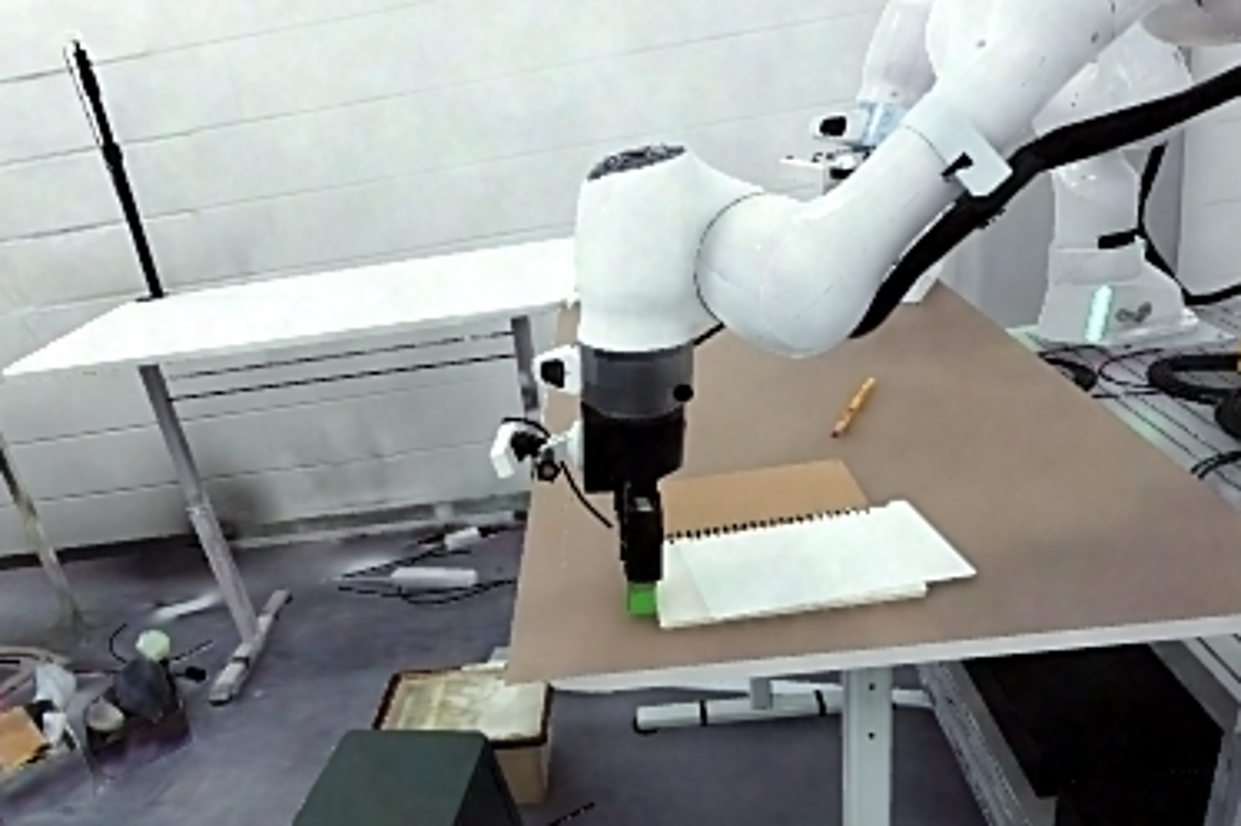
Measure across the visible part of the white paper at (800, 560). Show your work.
True size ≈ 20.8 cm
Edges: (694, 579), (938, 536)
Size in pixels = √((938 − 694)² + (579 − 536)²) = 248 px
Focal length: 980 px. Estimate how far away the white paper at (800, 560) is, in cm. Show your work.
Distance from the camera = focal length × true size / size in pixels = 980 × 20.8 / 248 = 82.2 cm
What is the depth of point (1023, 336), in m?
1.635
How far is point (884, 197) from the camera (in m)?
0.612
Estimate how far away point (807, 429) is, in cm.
109.0
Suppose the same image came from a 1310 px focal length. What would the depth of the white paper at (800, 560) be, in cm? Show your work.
Distance from the camera = focal length × true size / size in pixels = 1310 × 20.8 / 248 = 109.9 cm
